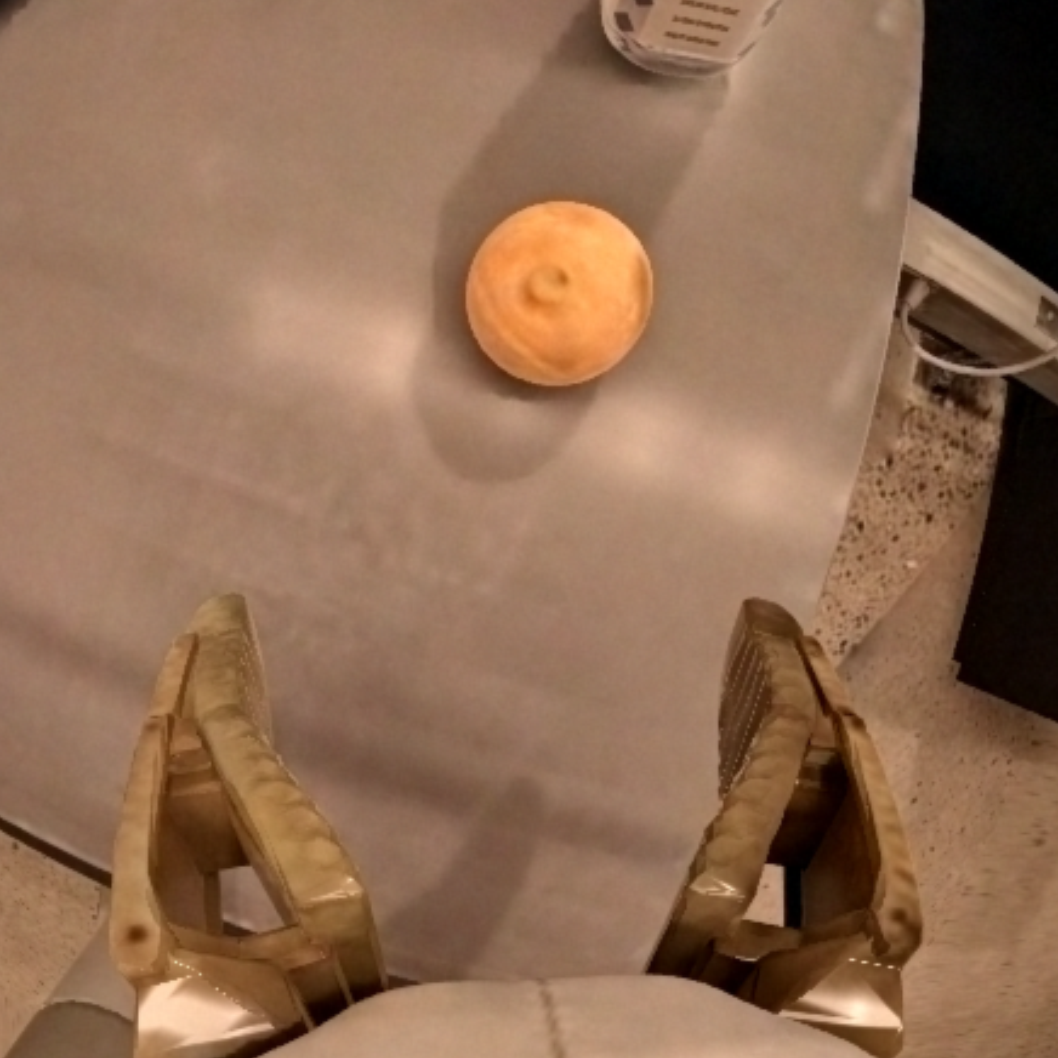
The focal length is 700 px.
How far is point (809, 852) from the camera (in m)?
0.103
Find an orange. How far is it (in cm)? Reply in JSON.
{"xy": [571, 265], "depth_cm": 17.9}
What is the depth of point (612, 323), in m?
0.187
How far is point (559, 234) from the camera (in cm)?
18.0
